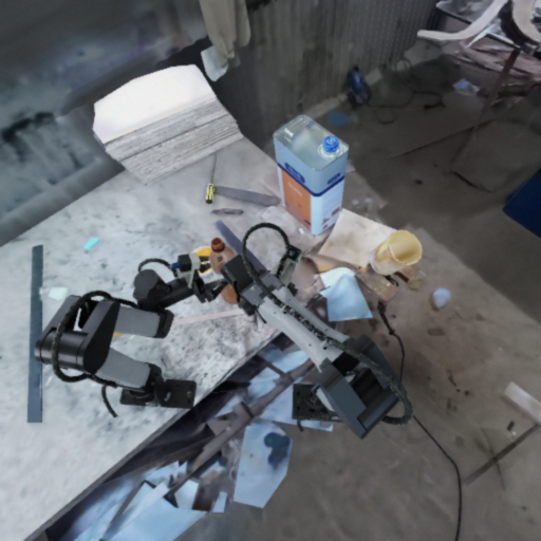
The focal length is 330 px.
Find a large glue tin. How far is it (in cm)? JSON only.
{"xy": [320, 197], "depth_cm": 88.6}
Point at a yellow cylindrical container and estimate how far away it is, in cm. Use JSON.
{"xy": [403, 249], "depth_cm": 93.2}
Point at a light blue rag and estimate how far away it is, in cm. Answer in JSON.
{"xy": [344, 288], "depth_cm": 104.6}
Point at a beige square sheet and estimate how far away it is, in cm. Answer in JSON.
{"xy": [355, 235], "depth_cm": 102.5}
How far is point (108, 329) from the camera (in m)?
0.580
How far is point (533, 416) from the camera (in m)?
1.664
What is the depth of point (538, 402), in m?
1.671
